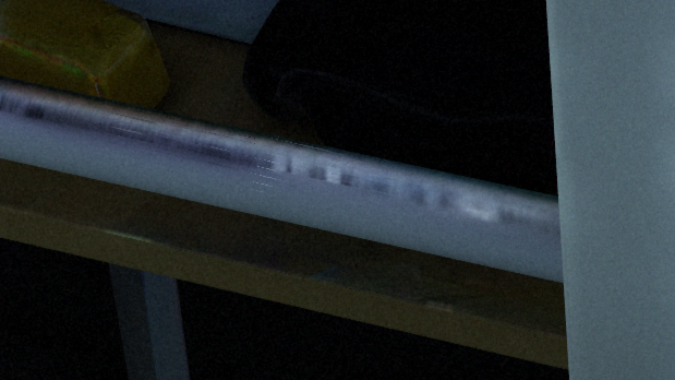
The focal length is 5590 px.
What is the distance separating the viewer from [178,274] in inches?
119.55

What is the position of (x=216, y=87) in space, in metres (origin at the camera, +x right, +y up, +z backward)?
(-0.067, 0.057, -3.115)

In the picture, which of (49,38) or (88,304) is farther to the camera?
(88,304)

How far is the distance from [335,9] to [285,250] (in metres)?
0.17

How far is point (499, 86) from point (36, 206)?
0.860 feet

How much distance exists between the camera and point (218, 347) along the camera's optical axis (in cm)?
396.4

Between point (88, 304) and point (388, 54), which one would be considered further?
point (88, 304)

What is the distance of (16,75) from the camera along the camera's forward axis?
3.08m

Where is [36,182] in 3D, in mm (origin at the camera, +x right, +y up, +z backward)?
(-165, 4, -3069)

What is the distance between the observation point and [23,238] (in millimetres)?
3067

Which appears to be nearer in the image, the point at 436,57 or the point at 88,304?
the point at 436,57

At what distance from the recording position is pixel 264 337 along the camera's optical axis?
396.8cm

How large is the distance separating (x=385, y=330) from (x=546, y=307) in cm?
100.1

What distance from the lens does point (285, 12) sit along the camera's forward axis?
3.12 meters

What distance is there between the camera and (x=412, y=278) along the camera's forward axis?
9.813ft

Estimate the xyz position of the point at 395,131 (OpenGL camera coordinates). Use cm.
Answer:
(3.1, 3.1, -299.0)

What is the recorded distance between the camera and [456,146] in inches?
117.46

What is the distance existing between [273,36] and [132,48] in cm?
9.1

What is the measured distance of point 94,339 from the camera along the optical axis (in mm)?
3980

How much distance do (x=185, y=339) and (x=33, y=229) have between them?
0.92 meters

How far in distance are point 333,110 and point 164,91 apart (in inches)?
6.15
